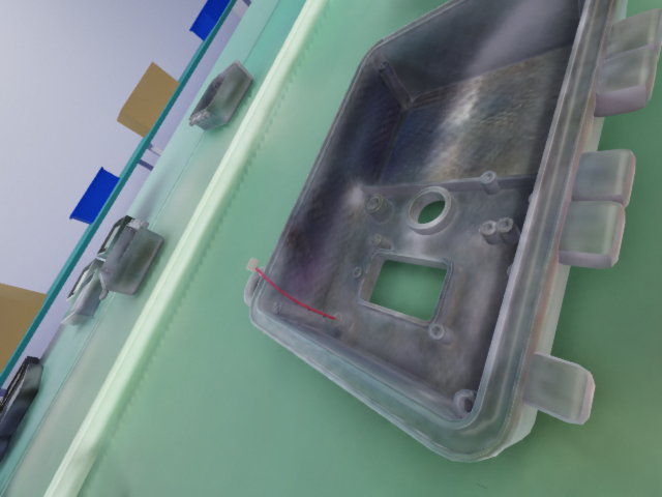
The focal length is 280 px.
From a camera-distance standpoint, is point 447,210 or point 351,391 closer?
point 351,391

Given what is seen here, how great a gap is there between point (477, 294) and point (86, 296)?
0.62 metres

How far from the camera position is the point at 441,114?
0.423 ft

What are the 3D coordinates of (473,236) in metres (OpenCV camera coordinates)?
(0.048, -0.004, 0.095)

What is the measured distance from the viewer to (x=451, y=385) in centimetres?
8.1

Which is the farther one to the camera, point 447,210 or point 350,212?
point 350,212

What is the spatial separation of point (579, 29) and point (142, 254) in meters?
0.44

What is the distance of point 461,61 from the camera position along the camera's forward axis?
0.12m

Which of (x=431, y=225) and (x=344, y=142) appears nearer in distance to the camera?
(x=431, y=225)

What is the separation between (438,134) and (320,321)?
9.7 centimetres

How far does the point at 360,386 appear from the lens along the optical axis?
67 millimetres

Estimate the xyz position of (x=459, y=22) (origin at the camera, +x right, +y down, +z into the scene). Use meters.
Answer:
(0.049, -0.086, 0.107)

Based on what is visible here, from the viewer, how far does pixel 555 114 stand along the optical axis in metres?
0.06

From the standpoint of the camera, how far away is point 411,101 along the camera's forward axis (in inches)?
5.77

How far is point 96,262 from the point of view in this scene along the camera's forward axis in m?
0.62

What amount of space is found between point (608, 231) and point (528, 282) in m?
0.01

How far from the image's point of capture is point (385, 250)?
0.366 feet

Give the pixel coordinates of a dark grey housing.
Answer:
(510, 235)
